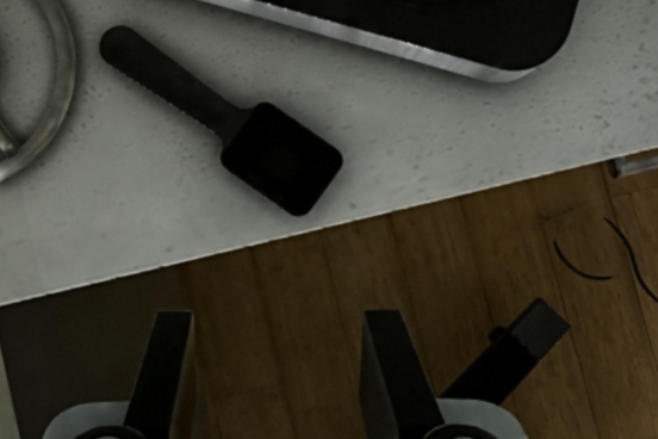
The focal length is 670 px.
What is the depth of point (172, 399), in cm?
10.2
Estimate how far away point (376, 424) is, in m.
0.12
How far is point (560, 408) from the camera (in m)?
1.25
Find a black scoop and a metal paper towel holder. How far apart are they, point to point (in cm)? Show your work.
Black scoop: pixel (292, 173), depth ~ 36.7 cm
Metal paper towel holder: pixel (1, 172), depth ~ 36.7 cm
Gap across the image ~ 15.9 cm
Depth gap = 36.7 - 36.7 = 0.0 cm
Distance = sqrt(gap across the image**2 + depth gap**2) = sqrt(15.9**2 + 0.0**2) = 15.9 cm
